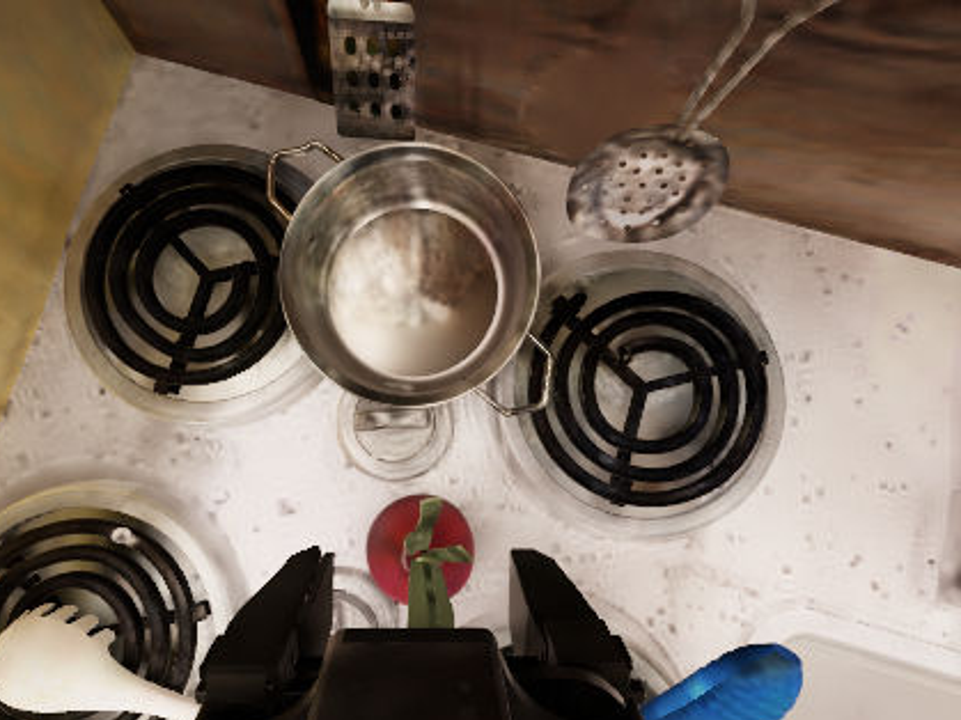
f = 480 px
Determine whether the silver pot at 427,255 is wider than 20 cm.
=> no
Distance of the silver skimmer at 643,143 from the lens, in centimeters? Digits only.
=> 13.9
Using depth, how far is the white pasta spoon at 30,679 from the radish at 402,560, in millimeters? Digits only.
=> 137
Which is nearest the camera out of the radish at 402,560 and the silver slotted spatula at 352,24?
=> silver slotted spatula
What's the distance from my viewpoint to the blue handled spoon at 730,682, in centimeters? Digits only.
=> 12.8
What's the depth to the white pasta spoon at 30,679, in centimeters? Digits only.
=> 16.9
